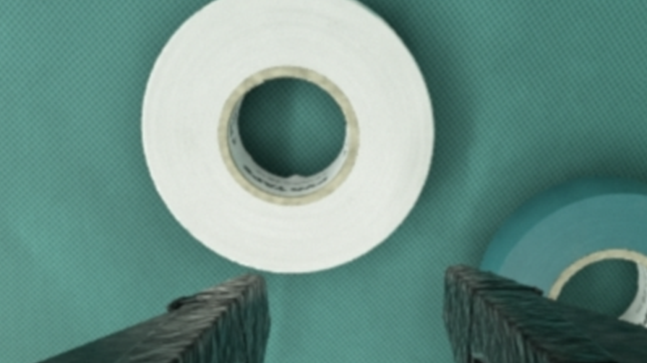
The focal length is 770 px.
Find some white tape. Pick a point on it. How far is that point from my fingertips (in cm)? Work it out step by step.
Where the fingertips would meet: at (355, 285), depth: about 17.0 cm
White tape: at (182, 115), depth: about 19.9 cm
Forward = object depth - fingertip depth = 19.9 - 17.0 = 2.9 cm
Right of the fingertips: about -4.5 cm
Down from the fingertips: about -4.3 cm
Total distance = sqrt(forward^2 + right^2 + down^2) = sqrt(2.9^2 + (-4.5)^2 + (-4.3)^2) = 6.9 cm
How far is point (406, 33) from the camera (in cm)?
21.3
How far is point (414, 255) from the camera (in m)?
0.237
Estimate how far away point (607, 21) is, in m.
0.213
